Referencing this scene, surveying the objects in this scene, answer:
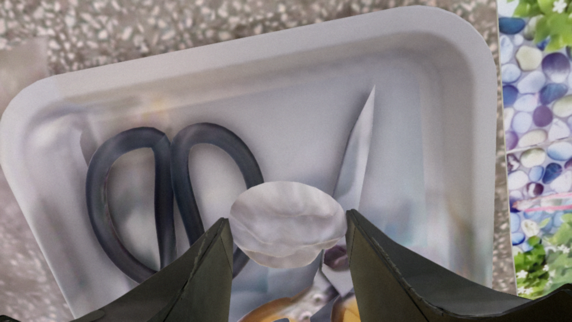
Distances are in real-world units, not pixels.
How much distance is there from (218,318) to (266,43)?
9.6cm

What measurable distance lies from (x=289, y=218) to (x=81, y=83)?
95 mm

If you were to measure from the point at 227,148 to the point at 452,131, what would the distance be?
97mm

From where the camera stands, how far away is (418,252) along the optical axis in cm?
23.1

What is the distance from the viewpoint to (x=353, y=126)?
7.72 inches

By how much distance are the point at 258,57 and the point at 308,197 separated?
0.061 metres

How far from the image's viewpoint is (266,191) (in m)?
0.134

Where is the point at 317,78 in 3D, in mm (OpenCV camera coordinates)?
(13, -35, 193)

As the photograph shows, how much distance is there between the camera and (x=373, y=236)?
116 millimetres

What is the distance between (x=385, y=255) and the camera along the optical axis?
0.101m

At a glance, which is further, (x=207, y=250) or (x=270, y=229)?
(x=270, y=229)

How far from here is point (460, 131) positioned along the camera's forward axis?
7.47 inches

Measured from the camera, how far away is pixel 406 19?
0.535 ft

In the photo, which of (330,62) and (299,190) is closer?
(299,190)

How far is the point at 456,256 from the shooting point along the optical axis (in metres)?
0.221

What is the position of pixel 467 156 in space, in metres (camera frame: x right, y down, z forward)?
(0.077, -0.002, 0.191)

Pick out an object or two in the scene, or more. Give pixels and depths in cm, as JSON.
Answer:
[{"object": "black scissors", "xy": [174, 184], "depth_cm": 20.4}]

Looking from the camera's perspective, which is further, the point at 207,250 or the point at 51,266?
the point at 51,266
